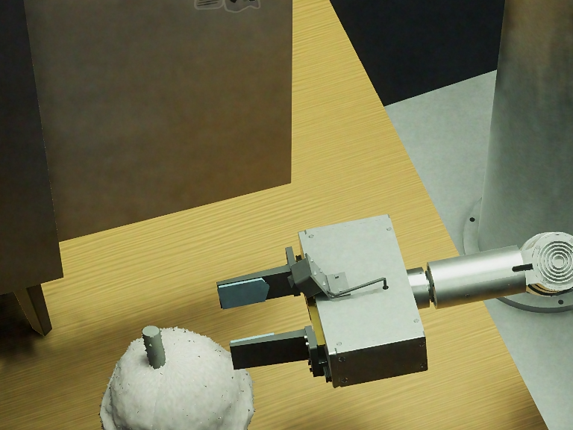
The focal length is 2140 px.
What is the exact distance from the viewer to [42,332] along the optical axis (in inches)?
82.80

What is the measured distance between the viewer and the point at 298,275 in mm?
1816

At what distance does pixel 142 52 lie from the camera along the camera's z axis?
1.830 metres

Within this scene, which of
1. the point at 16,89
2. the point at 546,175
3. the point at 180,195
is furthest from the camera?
the point at 546,175

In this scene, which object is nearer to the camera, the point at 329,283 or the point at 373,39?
the point at 329,283

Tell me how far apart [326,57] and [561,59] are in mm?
278

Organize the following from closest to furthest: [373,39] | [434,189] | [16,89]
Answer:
[16,89]
[434,189]
[373,39]

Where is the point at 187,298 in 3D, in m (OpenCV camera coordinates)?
(-0.098, 0.083, 2.134)

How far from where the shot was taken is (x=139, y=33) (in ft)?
5.936

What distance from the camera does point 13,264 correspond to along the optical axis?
1.969m

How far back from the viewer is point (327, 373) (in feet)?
5.936

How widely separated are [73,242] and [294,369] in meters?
0.271

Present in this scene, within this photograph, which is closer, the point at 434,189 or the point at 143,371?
the point at 143,371

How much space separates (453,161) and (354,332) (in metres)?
0.869

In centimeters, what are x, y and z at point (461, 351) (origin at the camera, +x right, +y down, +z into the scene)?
(17.1, 13.4, 209.6)

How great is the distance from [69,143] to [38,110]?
0.093 metres

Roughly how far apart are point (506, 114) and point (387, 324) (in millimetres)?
555

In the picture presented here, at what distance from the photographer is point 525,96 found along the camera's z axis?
7.360ft

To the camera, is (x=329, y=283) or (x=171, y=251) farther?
(x=171, y=251)

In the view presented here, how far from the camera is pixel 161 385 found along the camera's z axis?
1.872m

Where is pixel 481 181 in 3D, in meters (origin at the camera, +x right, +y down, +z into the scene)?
(0.239, -0.042, 2.623)

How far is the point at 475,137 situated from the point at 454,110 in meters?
0.050

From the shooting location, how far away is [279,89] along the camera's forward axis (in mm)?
1930
